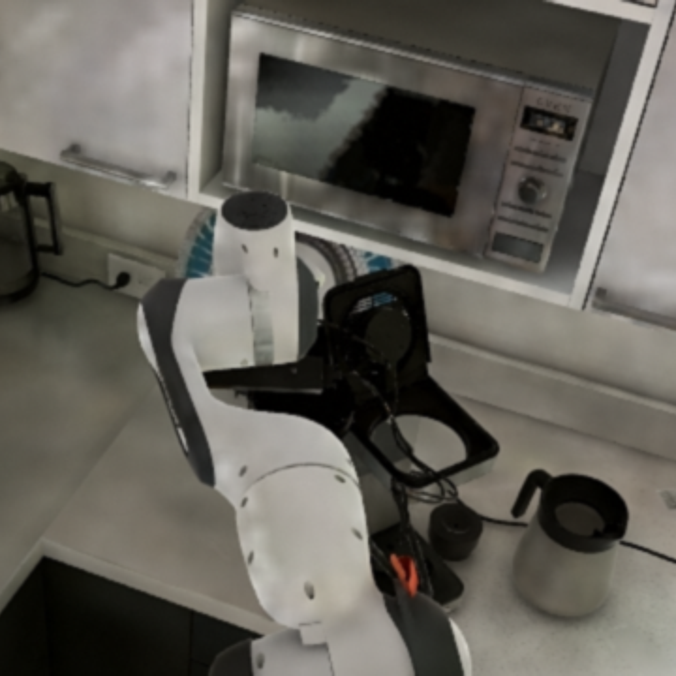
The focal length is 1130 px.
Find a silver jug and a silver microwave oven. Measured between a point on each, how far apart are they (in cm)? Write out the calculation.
Silver jug: pixel (579, 581), depth ≈ 169.8 cm
Silver microwave oven: pixel (549, 158), depth ≈ 143.4 cm
Offset across the image ≈ 60.0 cm
Depth offset = 169.8 - 143.4 = 26.4 cm
Distance = sqrt(offset across the image^2 + depth offset^2) = sqrt(60.0^2 + 26.4^2) = 65.6 cm
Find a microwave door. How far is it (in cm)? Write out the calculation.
Position in the image: (335, 124)
Edges: (227, 97), (504, 167)
Apparent span = sqrt((504 - 227)^2 + (167 - 97)^2) = 286 px
True span ≈ 38.8 cm
Distance = focal length * true span / apparent span = 1130 * 38.8 / 286 = 153.3 cm
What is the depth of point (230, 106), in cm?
155.1
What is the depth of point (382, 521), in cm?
178.3
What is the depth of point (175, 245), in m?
2.21
